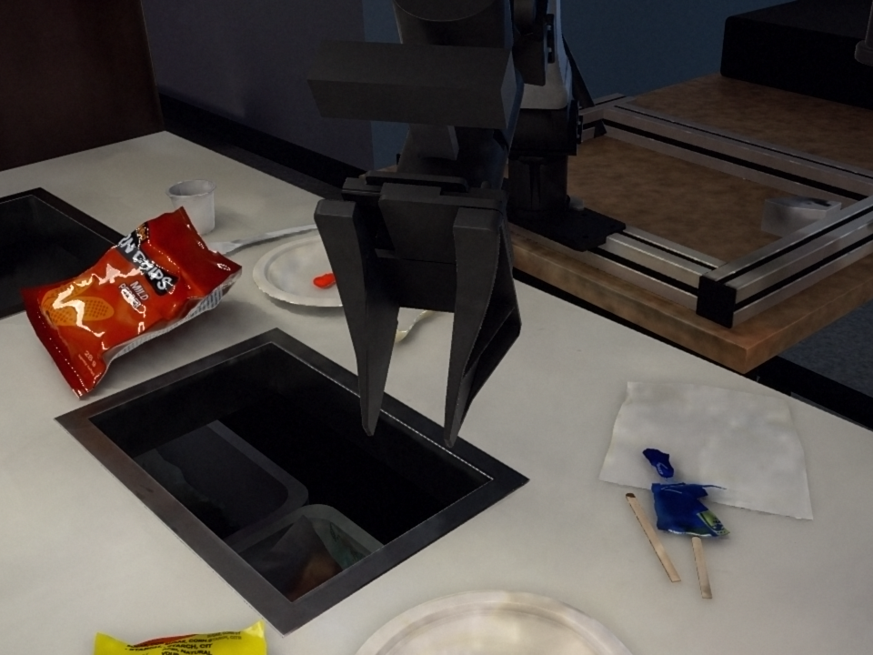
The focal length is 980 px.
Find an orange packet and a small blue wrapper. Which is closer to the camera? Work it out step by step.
Orange packet: pixel (181, 286), depth ≈ 75.2 cm
Small blue wrapper: pixel (682, 496), depth ≈ 59.4 cm
Compare the depths: 59.4 < 75.2
Closer: small blue wrapper
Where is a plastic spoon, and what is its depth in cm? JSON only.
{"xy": [238, 243], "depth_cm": 94.8}
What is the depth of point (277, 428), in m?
1.266
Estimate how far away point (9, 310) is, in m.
0.840
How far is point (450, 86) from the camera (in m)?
0.428
